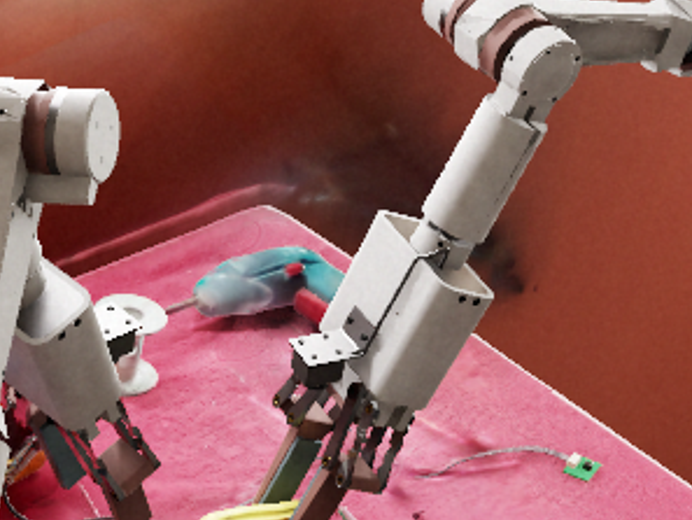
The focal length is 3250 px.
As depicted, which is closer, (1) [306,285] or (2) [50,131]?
(2) [50,131]

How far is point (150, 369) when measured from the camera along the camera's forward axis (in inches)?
92.53

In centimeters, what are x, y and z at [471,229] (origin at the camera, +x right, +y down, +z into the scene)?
(7.2, -1.7, 185.3)

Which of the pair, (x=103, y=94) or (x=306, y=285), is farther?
(x=306, y=285)

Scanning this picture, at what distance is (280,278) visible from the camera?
2.422 metres

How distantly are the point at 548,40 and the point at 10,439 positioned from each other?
1.828 ft

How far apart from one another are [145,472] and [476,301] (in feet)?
0.705

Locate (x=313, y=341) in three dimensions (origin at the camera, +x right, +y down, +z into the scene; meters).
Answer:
(-0.019, 0.047, 1.880)

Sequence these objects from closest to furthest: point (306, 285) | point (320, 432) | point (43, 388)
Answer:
point (43, 388) < point (320, 432) < point (306, 285)

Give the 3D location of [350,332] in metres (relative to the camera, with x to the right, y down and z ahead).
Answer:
(0.003, 0.042, 1.887)

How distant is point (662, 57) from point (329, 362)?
11.07 inches

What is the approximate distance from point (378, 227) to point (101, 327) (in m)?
0.190

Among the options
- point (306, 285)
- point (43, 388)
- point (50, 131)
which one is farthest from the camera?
point (306, 285)

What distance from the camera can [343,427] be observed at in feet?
6.196

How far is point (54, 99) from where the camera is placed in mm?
1596

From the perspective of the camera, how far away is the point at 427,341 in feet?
6.075

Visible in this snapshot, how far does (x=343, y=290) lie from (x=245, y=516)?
146mm

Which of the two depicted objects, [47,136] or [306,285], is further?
[306,285]

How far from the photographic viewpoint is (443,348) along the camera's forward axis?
6.106ft

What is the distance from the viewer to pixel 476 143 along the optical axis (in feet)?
6.033

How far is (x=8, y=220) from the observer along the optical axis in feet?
5.196

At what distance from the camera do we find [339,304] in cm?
190.5

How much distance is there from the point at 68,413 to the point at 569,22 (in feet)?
1.249
